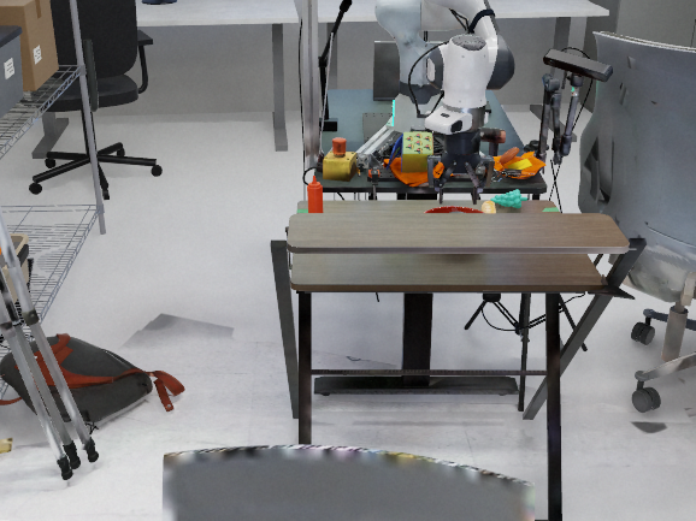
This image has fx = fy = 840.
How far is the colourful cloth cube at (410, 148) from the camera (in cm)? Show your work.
Physical span: about 10.5 cm
Edges: (410, 132), (410, 173)
Span in pixels = 173 - 132 = 41 px
Depth = focal length * physical span / span in pixels = 840 * 10.5 / 41 = 215.1 cm
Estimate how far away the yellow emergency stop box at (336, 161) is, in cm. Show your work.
Physical span: about 10.9 cm
Edges: (336, 138), (336, 180)
Span in pixels = 180 - 138 = 42 px
Depth = focal length * physical span / span in pixels = 840 * 10.9 / 42 = 218.0 cm
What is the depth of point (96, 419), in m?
2.370
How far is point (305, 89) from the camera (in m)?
2.212
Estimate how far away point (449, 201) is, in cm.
207.5
